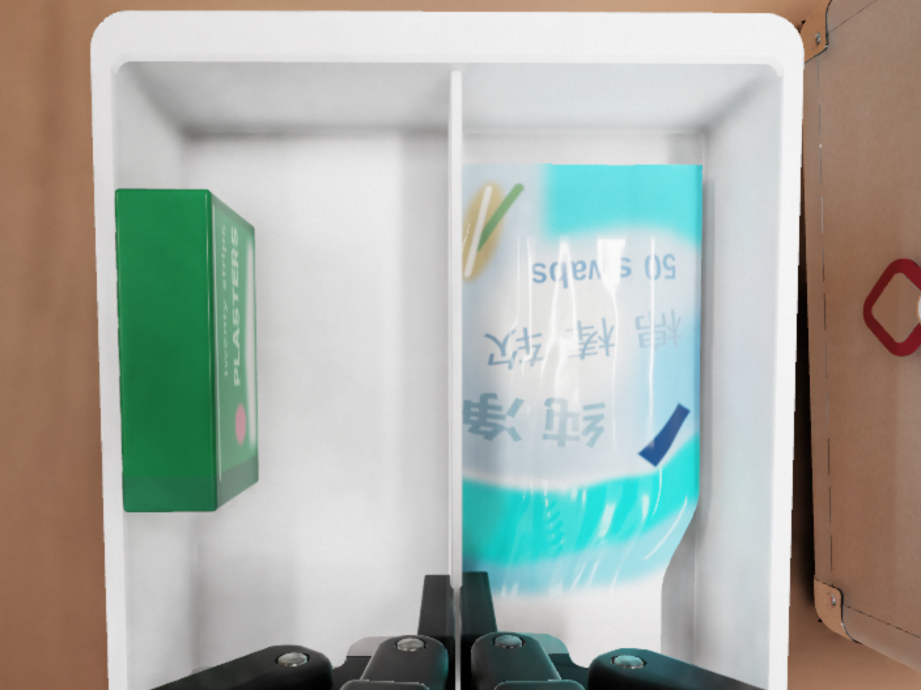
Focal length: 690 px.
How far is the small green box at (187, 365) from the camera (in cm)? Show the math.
Physical size ≈ 6.4 cm
Opposite edges: (184, 189), (190, 512)
Size in the image = √((190 − 184)² + (512 − 189)²) = 323 px
Depth = focal length × physical size / size in the image = 690 × 6.4 / 323 = 13.7 cm
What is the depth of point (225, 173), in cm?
17.0
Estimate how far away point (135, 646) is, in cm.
14.5
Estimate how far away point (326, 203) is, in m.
0.171
